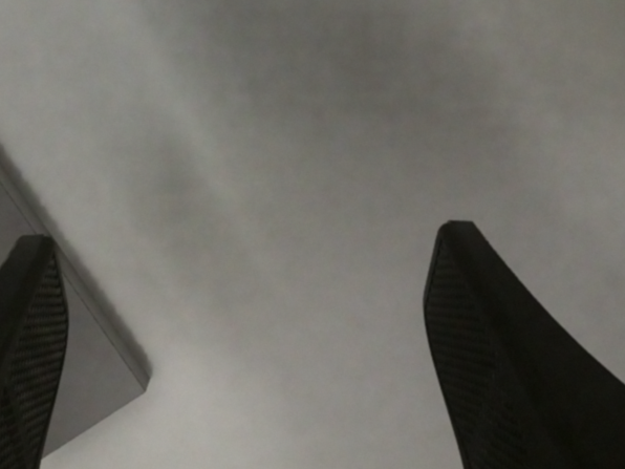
How far off is the surface at (223, 225) from whoever took this picture?
Answer:
9.7 inches
How far off is the surface at (27, 35) from whoever took this picture?
Answer:
9.2 inches
How far off is the surface at (245, 275) from whoever took this picture?
Answer:
9.8 inches
How far off is the surface at (143, 129) from whoever took this picture?
Answer:
9.4 inches
How far off is the surface at (20, 104) from whoever took this picture?
Answer:
9.3 inches
How far off is the surface at (105, 328) from whoever took this picture?
Answer:
9.3 inches
